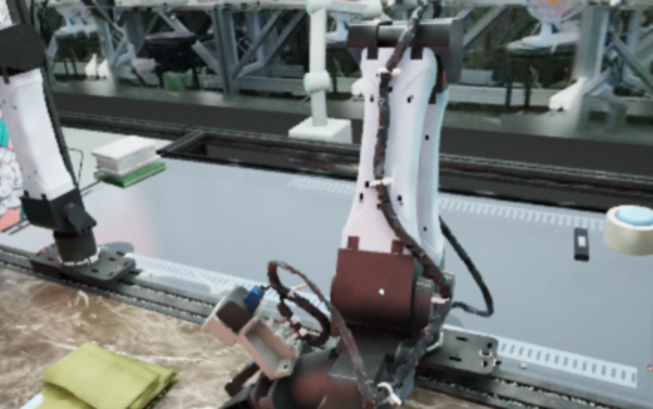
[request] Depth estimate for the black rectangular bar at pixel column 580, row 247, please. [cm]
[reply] About 96.0 centimetres
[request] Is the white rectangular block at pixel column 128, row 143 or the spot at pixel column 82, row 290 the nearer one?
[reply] The spot at pixel column 82, row 290
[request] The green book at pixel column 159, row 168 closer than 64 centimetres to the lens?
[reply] No
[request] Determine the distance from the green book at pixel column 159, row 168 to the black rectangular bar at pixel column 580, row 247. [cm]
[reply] About 94.7 centimetres
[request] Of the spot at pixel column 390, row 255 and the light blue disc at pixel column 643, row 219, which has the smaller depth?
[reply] The spot at pixel column 390, row 255
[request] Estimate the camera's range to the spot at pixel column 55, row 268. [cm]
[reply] About 100.5 centimetres
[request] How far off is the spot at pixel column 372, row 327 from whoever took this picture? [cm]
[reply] About 52.0 centimetres
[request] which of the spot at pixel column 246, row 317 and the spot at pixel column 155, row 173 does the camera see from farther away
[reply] The spot at pixel column 155, row 173
